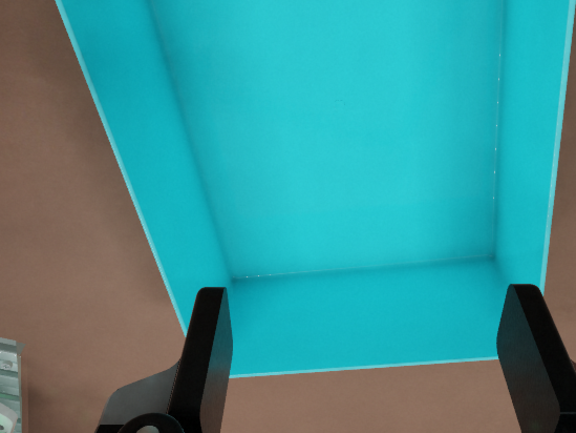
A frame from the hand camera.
The range from the camera to the spot at pixel (471, 367) is 23.3 inches.
Looking through the camera, the spot at pixel (143, 140) is about 15.3 inches away.
Measured from the camera, the closer of the spot at pixel (262, 42) and the spot at pixel (77, 215) is the spot at pixel (262, 42).
The spot at pixel (400, 35) appears at a camera distance of 16.1 inches.
Between the spot at pixel (319, 252) and the spot at pixel (544, 137), the one that lies farther from the camera is the spot at pixel (319, 252).
The spot at pixel (262, 42) lies at a distance from the spot at pixel (319, 252) of about 7.2 inches.
